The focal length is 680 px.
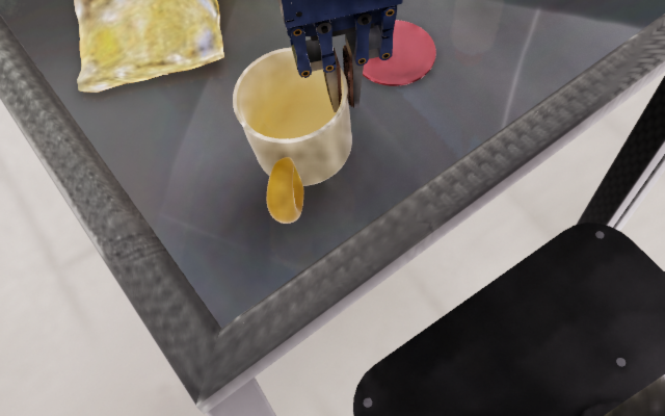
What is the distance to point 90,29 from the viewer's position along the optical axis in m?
0.74

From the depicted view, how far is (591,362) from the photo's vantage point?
907 mm

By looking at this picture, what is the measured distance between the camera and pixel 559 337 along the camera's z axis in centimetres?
92.5

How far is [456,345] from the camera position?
926mm

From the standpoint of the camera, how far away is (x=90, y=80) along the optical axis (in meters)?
0.70

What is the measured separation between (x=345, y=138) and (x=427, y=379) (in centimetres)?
46.4

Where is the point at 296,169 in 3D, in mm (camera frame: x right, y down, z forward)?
(-29, -32, 555)

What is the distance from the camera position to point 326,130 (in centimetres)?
52.4

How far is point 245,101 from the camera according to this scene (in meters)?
0.56

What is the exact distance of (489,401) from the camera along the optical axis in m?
0.89

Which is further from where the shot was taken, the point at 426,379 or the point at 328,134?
the point at 426,379

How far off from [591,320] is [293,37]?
2.188ft

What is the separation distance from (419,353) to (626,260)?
33.3 cm

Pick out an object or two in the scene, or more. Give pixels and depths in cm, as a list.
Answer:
- beige mug (270, 84): 58.2 cm

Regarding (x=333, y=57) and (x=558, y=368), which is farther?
(x=558, y=368)

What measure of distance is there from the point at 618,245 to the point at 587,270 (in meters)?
0.06

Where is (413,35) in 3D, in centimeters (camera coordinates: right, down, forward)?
(8.6, -18.3, 72.1)

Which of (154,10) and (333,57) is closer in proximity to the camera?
(333,57)
